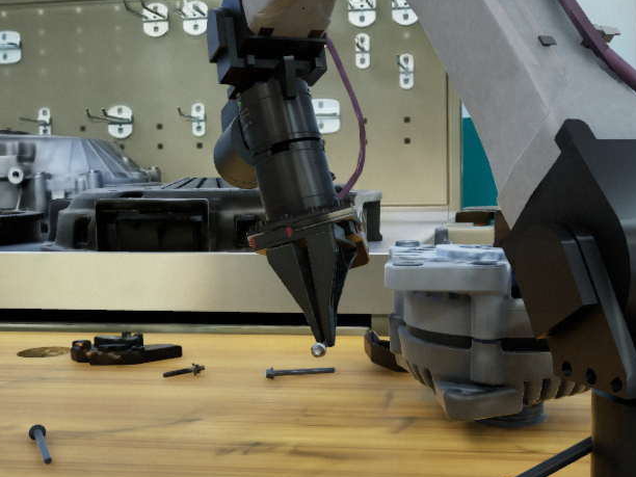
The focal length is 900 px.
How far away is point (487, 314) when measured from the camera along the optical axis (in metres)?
0.525

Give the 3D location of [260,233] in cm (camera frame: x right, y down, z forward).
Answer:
(-4.2, -0.4, 65.6)

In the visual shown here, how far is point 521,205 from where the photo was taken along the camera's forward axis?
351 millimetres

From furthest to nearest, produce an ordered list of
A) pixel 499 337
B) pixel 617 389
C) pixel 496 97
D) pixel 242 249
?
pixel 242 249, pixel 499 337, pixel 496 97, pixel 617 389

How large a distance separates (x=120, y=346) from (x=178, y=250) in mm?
216

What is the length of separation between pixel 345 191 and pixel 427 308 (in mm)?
277

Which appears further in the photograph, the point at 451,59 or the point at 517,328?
the point at 517,328

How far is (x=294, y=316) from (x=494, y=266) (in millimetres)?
456

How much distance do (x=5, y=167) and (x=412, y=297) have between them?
1.141m

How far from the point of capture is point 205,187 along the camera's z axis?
3.632 ft

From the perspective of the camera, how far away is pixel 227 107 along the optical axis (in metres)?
0.777

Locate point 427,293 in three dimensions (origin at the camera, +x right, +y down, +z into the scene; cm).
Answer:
(6.9, 3.5, 56.2)

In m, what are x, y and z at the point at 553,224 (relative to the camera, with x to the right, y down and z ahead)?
(0.084, -0.005, 0.317)

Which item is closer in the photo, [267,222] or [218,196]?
[267,222]

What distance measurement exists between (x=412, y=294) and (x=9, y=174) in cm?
110.8

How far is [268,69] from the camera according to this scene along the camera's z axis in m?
0.697

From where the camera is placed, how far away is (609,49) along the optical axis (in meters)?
0.363

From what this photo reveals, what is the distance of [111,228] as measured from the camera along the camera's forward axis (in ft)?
3.321

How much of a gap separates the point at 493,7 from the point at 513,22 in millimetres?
13

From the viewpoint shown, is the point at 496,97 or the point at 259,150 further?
the point at 259,150

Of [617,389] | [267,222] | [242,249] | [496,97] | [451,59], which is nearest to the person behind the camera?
[617,389]

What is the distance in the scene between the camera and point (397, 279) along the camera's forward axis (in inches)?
20.72

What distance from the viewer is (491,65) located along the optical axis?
0.381 m
